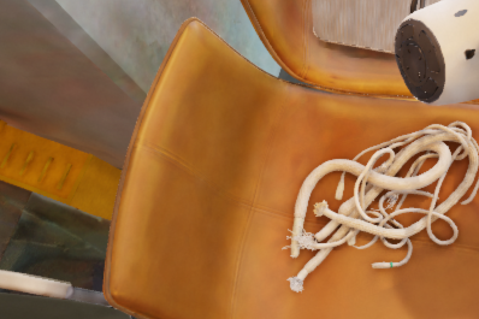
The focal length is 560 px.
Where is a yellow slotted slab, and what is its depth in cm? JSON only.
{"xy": [96, 181], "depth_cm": 147.4}
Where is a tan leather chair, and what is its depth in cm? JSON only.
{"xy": [243, 133], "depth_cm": 83.3}
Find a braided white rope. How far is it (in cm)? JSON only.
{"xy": [388, 232], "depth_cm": 82.4}
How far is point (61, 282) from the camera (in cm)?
99.0
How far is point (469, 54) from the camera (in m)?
0.418
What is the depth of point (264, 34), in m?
0.813
